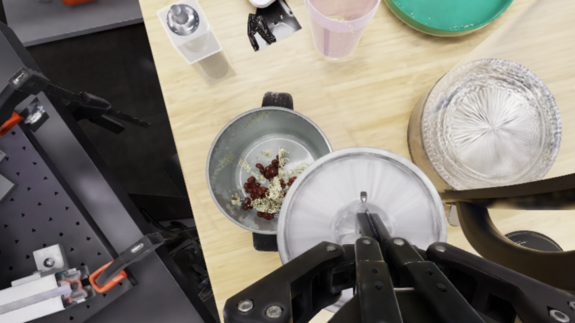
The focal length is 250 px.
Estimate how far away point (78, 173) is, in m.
0.36
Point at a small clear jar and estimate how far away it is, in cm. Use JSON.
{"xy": [174, 19], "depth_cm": 21.9}
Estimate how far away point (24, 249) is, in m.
0.34
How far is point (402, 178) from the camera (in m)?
0.18
